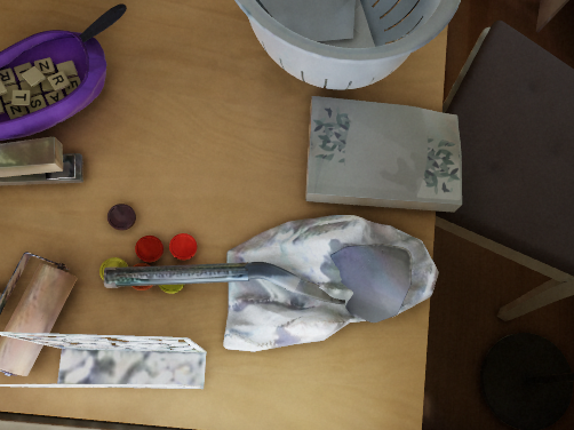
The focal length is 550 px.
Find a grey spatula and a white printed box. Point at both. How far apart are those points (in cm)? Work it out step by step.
Grey spatula: pixel (377, 300), depth: about 61.8 cm
White printed box: pixel (349, 151), depth: about 66.6 cm
Offset in the image plane: about 18.1 cm
Depth offset = 66.6 - 61.8 = 4.8 cm
Distance = sqrt(offset in the image plane^2 + depth offset^2) = sqrt(18.1^2 + 4.8^2) = 18.7 cm
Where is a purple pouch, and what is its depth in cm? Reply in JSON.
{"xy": [20, 52], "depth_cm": 62.1}
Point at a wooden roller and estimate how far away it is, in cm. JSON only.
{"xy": [48, 299], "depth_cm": 57.1}
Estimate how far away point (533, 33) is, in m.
1.68
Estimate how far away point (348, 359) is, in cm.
64.1
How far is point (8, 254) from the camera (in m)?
0.61
